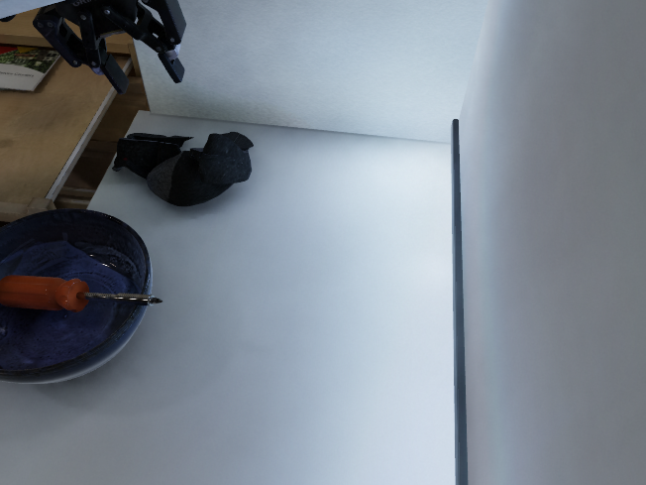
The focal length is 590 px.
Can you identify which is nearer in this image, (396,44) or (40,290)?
(40,290)

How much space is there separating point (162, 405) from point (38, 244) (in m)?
0.215

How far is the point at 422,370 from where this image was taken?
1.771 feet

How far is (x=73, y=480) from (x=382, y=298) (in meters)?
0.319

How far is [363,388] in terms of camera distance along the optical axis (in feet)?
1.726

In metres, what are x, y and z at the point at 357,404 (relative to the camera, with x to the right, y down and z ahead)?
(0.030, 0.142, 0.516)

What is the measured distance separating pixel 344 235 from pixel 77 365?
0.303 metres

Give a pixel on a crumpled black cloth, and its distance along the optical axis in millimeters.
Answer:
(158,166), 669 millimeters

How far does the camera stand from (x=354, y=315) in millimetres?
576

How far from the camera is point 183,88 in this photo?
73.9 cm

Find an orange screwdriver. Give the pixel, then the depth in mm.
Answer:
(36, 298), 520 mm

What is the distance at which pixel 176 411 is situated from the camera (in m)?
0.506

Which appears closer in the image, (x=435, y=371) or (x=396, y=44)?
(x=435, y=371)

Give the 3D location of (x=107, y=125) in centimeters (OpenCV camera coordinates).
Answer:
(-39.8, -21.6, 107.4)

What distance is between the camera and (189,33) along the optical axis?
0.679 m

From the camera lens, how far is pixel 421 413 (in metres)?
0.513

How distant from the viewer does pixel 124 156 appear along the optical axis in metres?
0.671

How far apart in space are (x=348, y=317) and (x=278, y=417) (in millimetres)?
121

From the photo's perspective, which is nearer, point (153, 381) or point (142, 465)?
point (142, 465)
